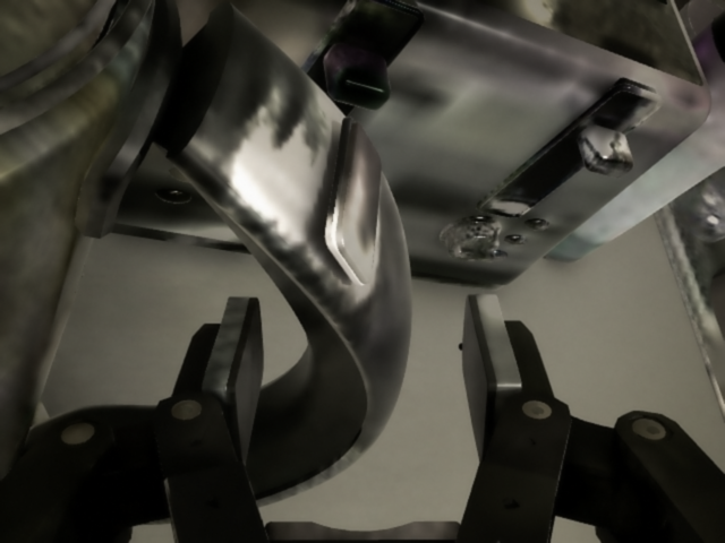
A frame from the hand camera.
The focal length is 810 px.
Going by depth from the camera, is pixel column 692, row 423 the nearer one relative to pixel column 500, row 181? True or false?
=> False
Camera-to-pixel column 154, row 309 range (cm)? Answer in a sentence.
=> Its depth is about 37.2 cm.
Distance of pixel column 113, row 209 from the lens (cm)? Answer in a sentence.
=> It's 11.6 cm away.
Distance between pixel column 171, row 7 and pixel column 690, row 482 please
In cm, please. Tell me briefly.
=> 11.0 cm
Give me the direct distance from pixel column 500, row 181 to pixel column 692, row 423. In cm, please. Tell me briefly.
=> Roughly 26.3 cm in a straight line.
